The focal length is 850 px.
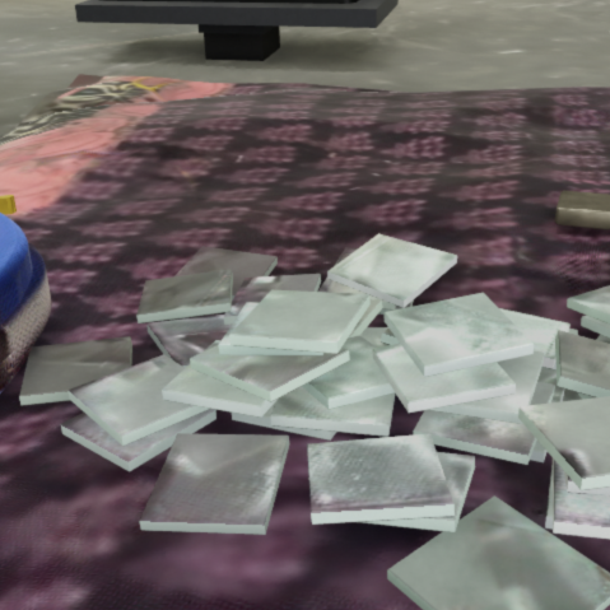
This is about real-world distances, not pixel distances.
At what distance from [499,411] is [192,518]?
0.223 feet

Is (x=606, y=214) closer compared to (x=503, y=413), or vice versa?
(x=503, y=413)

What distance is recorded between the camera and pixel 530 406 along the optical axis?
17.5 centimetres

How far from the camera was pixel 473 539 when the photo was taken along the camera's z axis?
15.2cm

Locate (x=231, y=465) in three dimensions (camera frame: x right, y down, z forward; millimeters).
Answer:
(-15, 33, 174)

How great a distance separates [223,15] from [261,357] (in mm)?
471

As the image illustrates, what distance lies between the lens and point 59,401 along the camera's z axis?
0.205 metres

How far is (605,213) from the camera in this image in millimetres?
282

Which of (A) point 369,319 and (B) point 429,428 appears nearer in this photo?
(B) point 429,428

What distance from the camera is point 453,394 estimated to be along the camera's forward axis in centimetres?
18.1

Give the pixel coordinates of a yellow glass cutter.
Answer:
(604, 213)

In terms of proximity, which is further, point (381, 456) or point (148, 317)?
point (148, 317)

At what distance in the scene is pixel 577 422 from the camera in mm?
168

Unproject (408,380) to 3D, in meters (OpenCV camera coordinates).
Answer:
(0.023, 0.016, 0.186)

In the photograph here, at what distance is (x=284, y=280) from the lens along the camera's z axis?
25.9cm

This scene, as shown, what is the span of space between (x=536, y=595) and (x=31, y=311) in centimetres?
14.2

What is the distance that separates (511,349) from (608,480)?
0.145 feet

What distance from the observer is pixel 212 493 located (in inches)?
6.56
